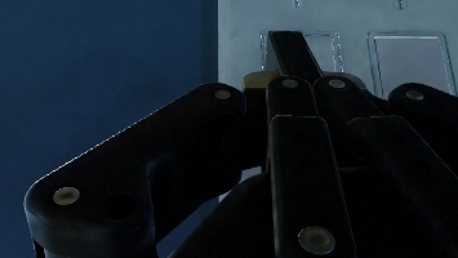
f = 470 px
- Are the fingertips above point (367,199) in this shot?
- yes
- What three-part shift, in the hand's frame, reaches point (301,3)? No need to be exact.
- 1 in right, 0 in up, 2 in forward
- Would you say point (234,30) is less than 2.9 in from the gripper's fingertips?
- yes
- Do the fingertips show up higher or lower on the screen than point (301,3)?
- lower
